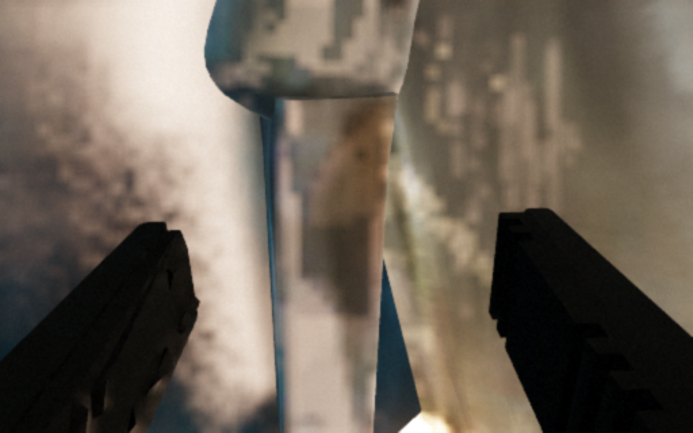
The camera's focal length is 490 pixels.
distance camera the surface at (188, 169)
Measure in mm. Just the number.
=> 110
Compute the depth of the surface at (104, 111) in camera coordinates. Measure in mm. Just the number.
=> 98
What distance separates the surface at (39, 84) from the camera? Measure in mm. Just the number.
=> 91
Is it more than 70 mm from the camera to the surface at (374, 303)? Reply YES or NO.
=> YES
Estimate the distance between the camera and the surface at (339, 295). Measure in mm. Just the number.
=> 94
